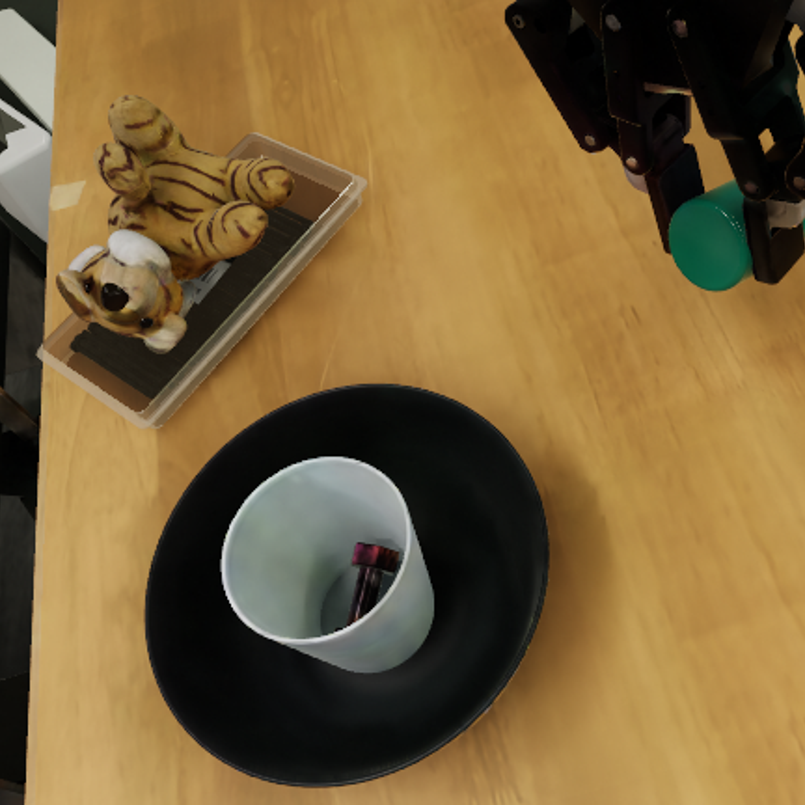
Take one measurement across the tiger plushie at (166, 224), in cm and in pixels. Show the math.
Actual span ≈ 11.3 cm
Opposite edges: (116, 333), (201, 151)
Span in the image = √((201 − 116)² + (333 − 151)²) = 201 px
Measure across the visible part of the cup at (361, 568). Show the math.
Actual span ≈ 9.0 cm
Opposite edges: (234, 518), (433, 597)
Span in the image = √((433 − 234)² + (597 − 518)²) = 214 px
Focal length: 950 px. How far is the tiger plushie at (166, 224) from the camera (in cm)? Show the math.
Distance = focal length × actual span / span in the image = 950 × 11.3 / 201 = 53.4 cm
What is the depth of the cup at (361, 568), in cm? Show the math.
Distance = focal length × actual span / span in the image = 950 × 9.0 / 214 = 40.0 cm
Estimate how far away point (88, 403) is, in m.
0.55
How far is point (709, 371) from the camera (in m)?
0.47
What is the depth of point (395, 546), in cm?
43.3
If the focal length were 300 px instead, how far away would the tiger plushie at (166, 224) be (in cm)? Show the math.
Distance = focal length × actual span / span in the image = 300 × 11.3 / 201 = 16.9 cm
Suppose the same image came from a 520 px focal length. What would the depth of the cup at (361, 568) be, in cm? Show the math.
Distance = focal length × actual span / span in the image = 520 × 9.0 / 214 = 21.9 cm
